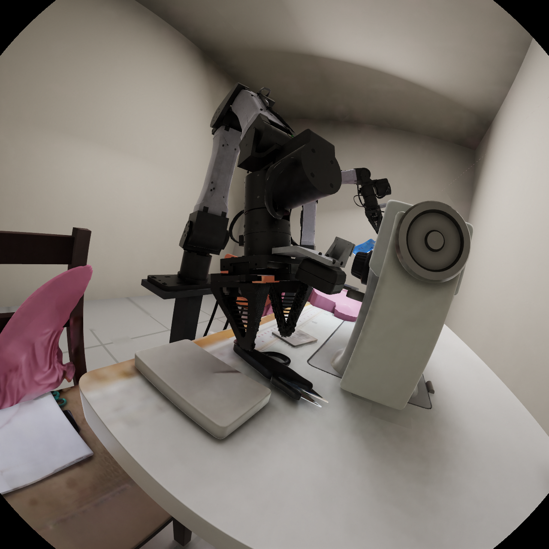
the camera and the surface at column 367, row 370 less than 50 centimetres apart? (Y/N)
Y
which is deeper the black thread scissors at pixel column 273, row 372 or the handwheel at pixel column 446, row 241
The more distant is the black thread scissors.
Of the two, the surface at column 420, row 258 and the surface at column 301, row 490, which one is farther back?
The more distant is the surface at column 420, row 258.
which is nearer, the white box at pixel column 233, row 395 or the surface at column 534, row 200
Closer: the white box at pixel column 233, row 395
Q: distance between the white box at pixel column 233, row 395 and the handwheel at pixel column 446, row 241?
I'd say 22.6 centimetres.
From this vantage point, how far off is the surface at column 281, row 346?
Looks like 32.8 centimetres.
